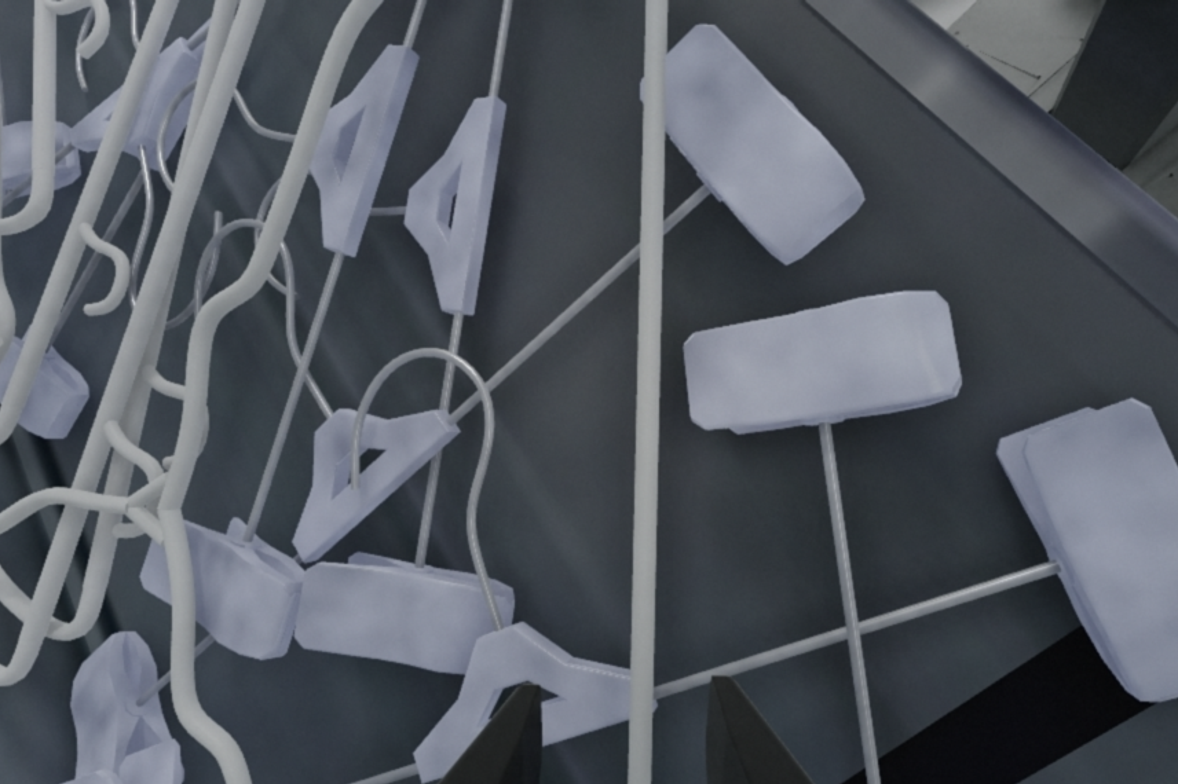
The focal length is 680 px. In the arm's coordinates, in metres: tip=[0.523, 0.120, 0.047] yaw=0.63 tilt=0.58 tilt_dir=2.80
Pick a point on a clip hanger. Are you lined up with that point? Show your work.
Clip hanger: pixel (174, 74)
Spot straight below the gripper: (714, 631)
Offset right in the picture ≈ -0.181 m
Offset up in the picture ≈ 0.163 m
Picture right, in the arm's axes = (cos(yaw), sin(yaw)) = (cos(0.63), sin(0.63)) = (0.808, 0.589)
Picture up, in the arm's axes = (-sin(yaw), cos(yaw)) = (-0.589, 0.808)
Move = offset right × picture right + offset up × picture up = -0.181 × (0.808, 0.589) + 0.163 × (-0.589, 0.808) = (-0.242, 0.025) m
Target = tip + move = (0.523, 0.120) + (-0.242, 0.025) = (0.281, 0.145) m
Length of the move = √((-0.242)² + 0.025²) = 0.243 m
Lined up (within 0.02 m)? 0.243 ≥ 0.02, so no
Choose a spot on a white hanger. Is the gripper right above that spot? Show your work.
White hanger: pixel (313, 124)
Spot straight below the gripper: (714, 631)
Offset right in the picture ≈ -0.092 m
Offset up in the picture ≈ 0.118 m
Picture right, in the arm's axes = (cos(yaw), sin(yaw)) = (cos(0.63), sin(0.63)) = (0.808, 0.589)
Picture up, in the arm's axes = (-sin(yaw), cos(yaw)) = (-0.589, 0.808)
Move = offset right × picture right + offset up × picture up = -0.092 × (0.808, 0.589) + 0.118 × (-0.589, 0.808) = (-0.144, 0.041) m
Target = tip + move = (0.523, 0.120) + (-0.144, 0.041) = (0.379, 0.161) m
Length of the move = √((-0.144)² + 0.041²) = 0.150 m
Lined up (within 0.02 m)? 0.150 ≥ 0.02, so no
